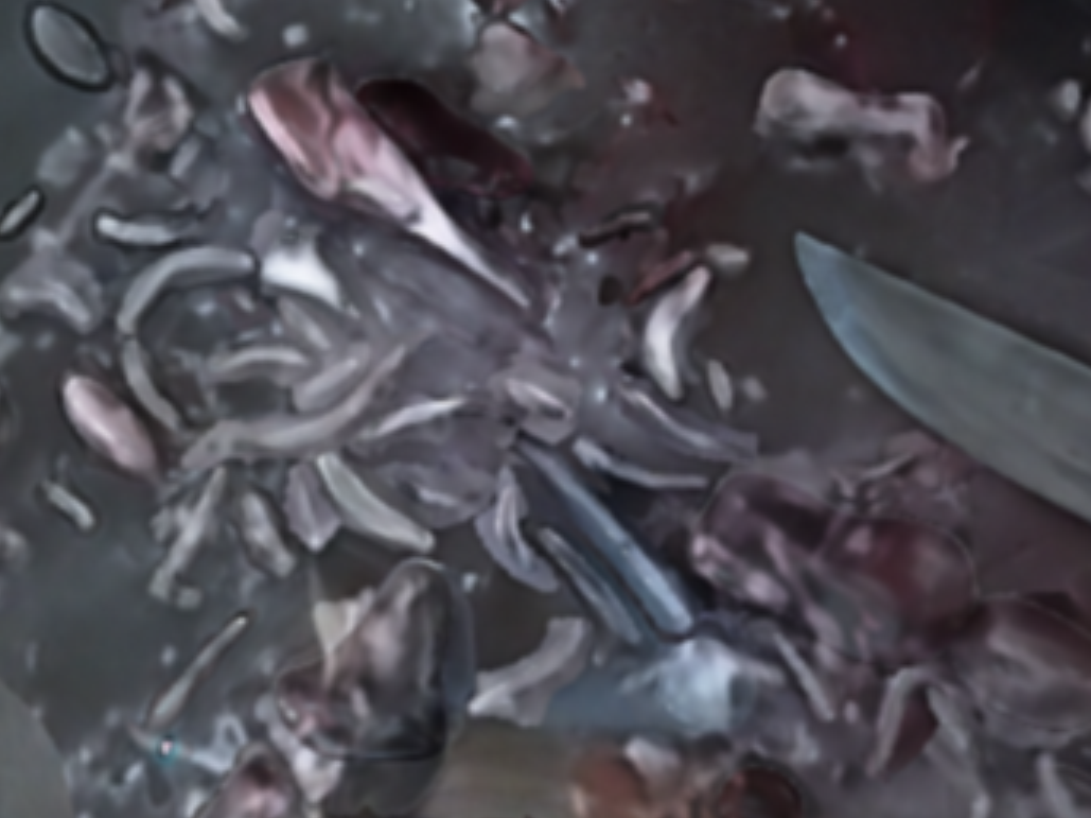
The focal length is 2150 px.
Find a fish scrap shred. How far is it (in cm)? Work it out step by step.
Position in the image: (373, 434)
Endpoints: (366, 422), (527, 414)
Size in the image = sqrt((527 - 366)^2 + (422 - 414)^2) = 161 px
Actual size ≈ 5.5 cm
Depth = focal length * actual size / size in the image = 2150 * 5.5 / 161 = 73.4 cm
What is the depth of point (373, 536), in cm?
70.9
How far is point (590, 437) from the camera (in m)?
0.73
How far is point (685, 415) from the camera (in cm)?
73.1
